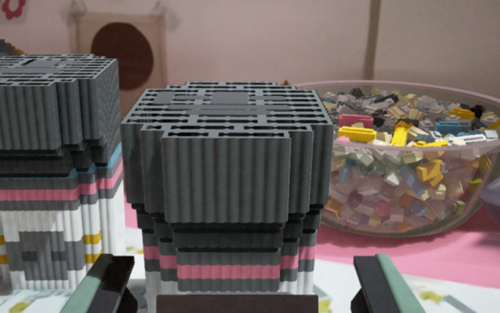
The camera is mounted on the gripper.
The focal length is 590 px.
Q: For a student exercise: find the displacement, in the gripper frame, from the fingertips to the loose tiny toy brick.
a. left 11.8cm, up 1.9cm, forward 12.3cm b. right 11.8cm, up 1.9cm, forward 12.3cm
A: b.
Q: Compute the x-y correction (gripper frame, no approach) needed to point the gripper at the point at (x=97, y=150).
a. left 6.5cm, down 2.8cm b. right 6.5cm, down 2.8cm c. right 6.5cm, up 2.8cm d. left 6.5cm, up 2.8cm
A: d.
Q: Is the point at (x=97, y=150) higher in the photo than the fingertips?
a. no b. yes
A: b.
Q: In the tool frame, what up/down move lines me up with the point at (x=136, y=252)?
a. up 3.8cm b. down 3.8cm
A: b.
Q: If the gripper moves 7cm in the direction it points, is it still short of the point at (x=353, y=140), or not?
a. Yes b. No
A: a.
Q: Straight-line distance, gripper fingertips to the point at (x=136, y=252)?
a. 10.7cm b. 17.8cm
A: a.
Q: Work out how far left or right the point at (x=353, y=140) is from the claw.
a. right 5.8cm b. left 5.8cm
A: a.
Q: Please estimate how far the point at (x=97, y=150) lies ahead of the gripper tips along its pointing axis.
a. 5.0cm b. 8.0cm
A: a.
